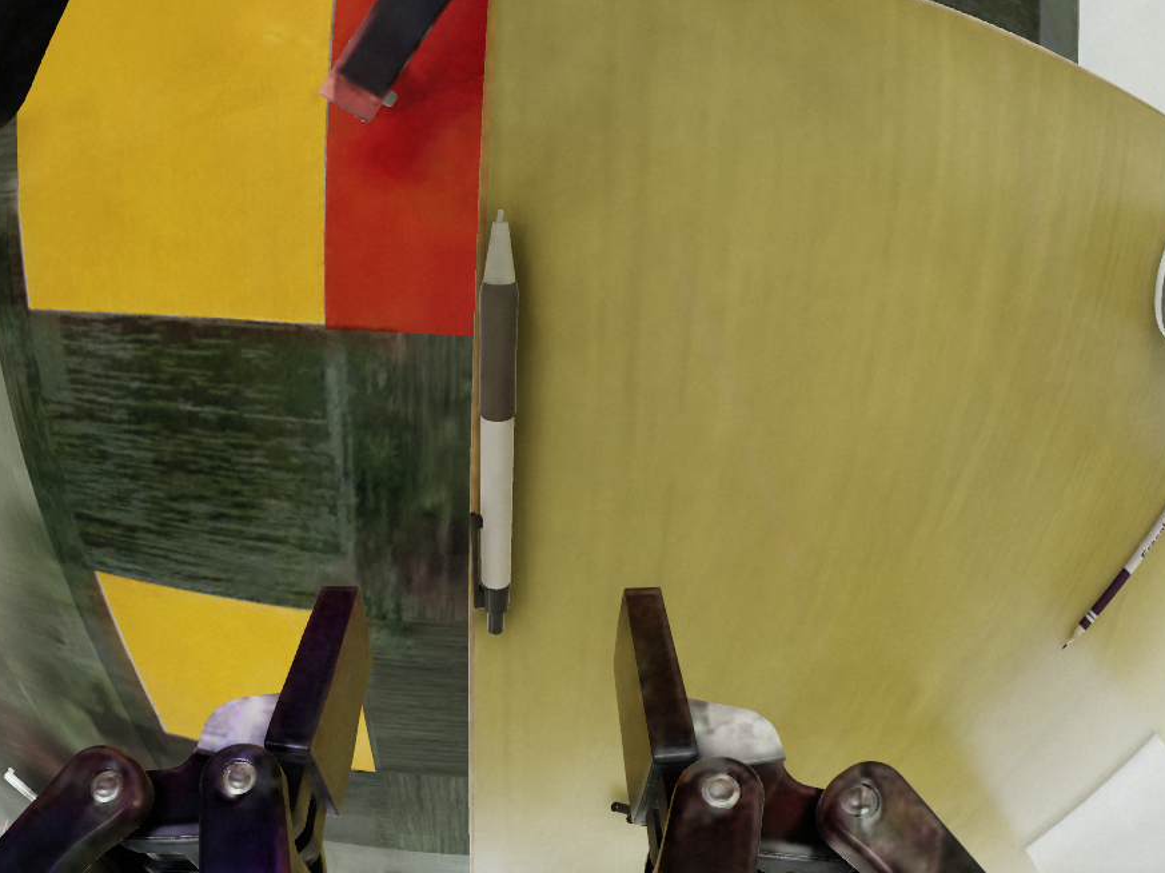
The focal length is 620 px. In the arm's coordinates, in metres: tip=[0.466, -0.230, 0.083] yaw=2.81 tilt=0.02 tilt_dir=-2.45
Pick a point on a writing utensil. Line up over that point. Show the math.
Writing utensil: pixel (1102, 600)
Going straight down, the gripper lands at: (497, 449)
Offset right in the picture ≈ 0.341 m
Offset up in the picture ≈ -0.124 m
Picture right, in the arm's axes = (cos(yaw), sin(yaw)) = (cos(2.81), sin(2.81)) = (-0.946, 0.326)
Picture up, in the arm's axes = (-sin(yaw), cos(yaw)) = (-0.326, -0.946)
Move = offset right × picture right + offset up × picture up = 0.341 × (-0.946, 0.326) + (-0.124) × (-0.326, -0.946) = (-0.282, 0.228) m
Goal = tip + move = (0.466, -0.230) + (-0.282, 0.228) = (0.184, -0.002) m
Length of the move = √((-0.282)² + 0.228²) = 0.363 m
Already lined up (within 0.02 m)? 0.363 ≥ 0.02, so no
